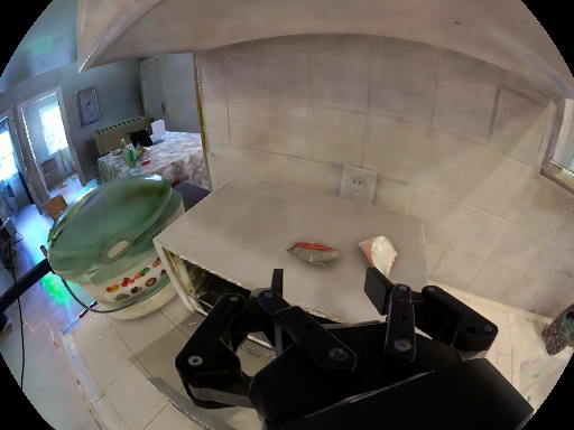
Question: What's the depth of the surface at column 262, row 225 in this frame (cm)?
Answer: 29.9 centimetres

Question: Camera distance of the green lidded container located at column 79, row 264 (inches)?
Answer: 9.2 inches

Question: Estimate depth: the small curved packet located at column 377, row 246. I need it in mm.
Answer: 236 millimetres

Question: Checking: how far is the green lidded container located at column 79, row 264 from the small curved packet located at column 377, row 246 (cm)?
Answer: 44.2 centimetres

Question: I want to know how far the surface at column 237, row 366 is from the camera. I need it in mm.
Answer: 61 millimetres

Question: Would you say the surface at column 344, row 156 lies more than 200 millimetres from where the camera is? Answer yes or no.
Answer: yes

